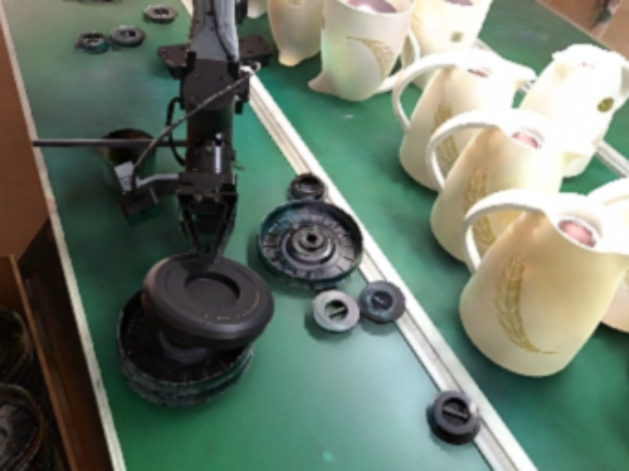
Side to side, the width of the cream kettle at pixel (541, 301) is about 18.1 cm.
